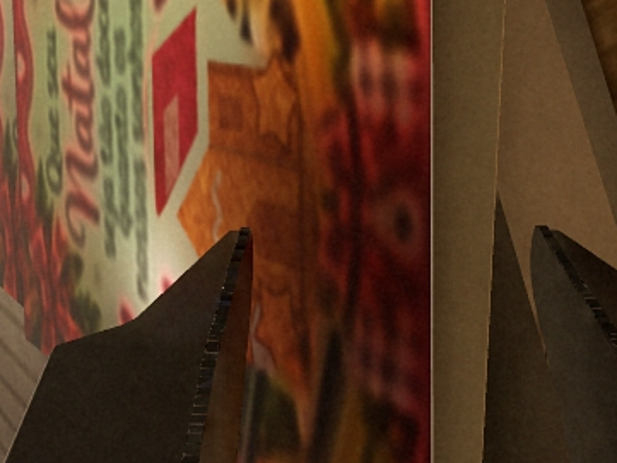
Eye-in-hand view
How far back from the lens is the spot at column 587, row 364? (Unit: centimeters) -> 9.4 centimeters, roughly.
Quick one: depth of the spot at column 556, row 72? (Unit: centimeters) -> Maybe 19.4 centimeters.
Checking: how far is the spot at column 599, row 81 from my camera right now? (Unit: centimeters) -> About 117.9 centimeters from the camera.
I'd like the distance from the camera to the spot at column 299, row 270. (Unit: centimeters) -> 14.3 centimeters or so.
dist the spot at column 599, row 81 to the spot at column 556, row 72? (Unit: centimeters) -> About 103.3 centimeters.
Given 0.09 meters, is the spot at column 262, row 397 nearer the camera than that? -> No
